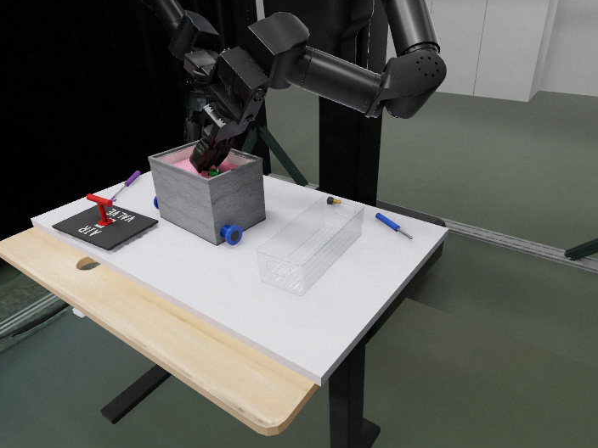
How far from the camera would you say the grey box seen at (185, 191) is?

91.5 cm

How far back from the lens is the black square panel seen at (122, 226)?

97.4 cm

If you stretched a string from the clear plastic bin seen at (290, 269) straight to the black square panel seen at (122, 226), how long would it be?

44.2 cm

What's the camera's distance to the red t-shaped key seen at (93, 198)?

96.1 cm

